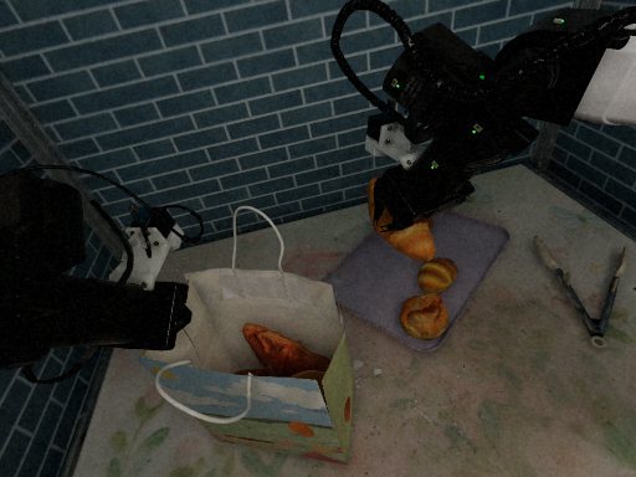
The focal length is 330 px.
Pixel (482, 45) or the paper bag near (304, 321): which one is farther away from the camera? pixel (482, 45)
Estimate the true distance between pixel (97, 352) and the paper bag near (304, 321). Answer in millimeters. 557 mm
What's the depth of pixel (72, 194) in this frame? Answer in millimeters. 278 mm
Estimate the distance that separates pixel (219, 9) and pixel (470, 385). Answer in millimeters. 786 mm
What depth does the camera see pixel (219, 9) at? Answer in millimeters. 610 mm
